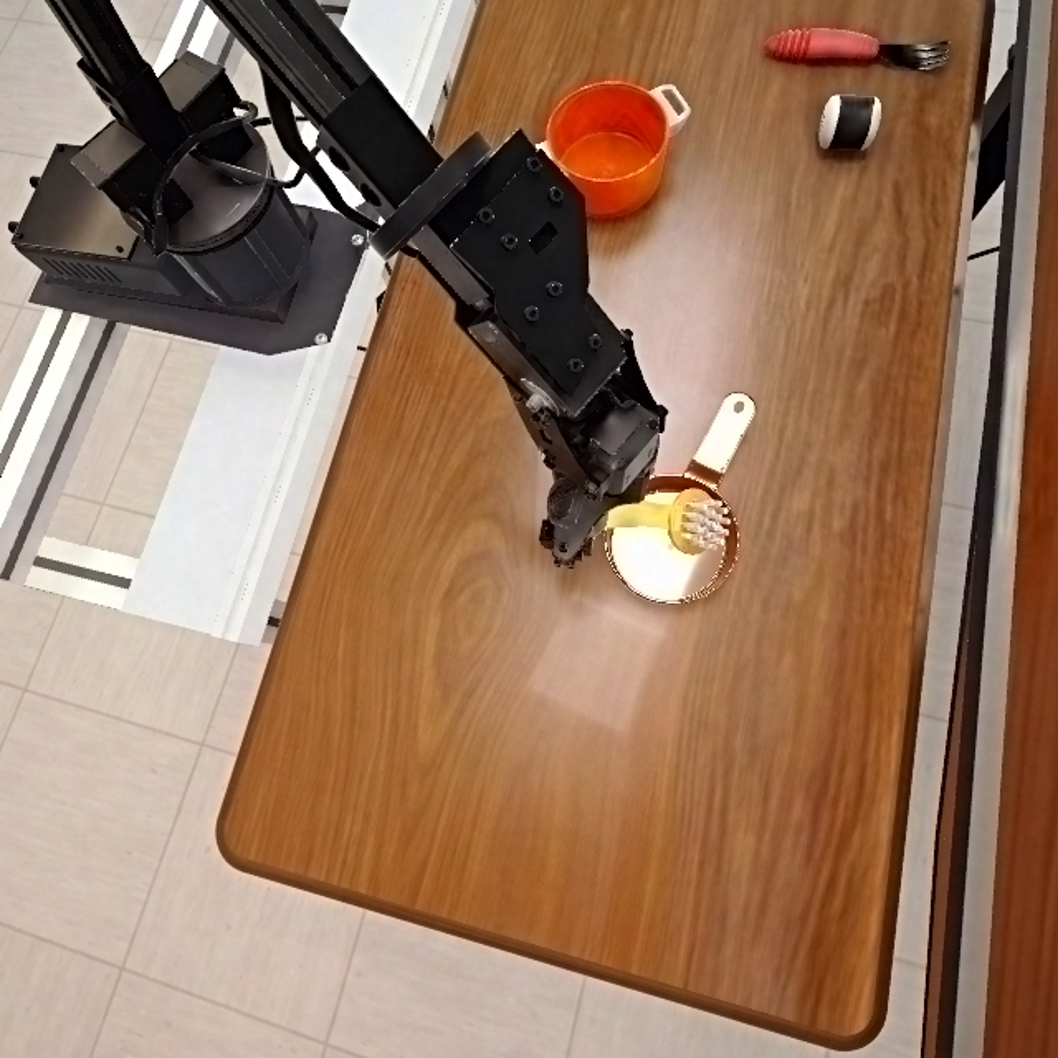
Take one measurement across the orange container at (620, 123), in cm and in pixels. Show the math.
Physical size ≈ 8.7 cm
Edge pixels: (583, 87), (657, 186)
Size in the image = √((657 − 583)² + (186 − 87)²) = 124 px
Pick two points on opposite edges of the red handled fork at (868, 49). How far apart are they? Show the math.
Physical size ≈ 13.4 cm
Edge pixels: (767, 39), (948, 57)
Size in the image = √((948 − 767)² + (57 − 39)²) = 182 px
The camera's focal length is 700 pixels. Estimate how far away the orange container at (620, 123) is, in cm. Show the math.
Distance = focal length × physical size / size in the image = 700 × 8.7 / 124 = 49.1 cm
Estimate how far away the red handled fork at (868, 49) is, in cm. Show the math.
Distance = focal length × physical size / size in the image = 700 × 13.4 / 182 = 51.5 cm
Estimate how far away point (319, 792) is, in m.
0.437
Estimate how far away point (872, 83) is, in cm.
52.9
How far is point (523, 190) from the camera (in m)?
0.229
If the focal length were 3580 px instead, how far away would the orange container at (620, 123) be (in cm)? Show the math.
Distance = focal length × physical size / size in the image = 3580 × 8.7 / 124 = 251.2 cm
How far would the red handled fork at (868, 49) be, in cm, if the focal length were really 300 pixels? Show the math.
Distance = focal length × physical size / size in the image = 300 × 13.4 / 182 = 22.1 cm
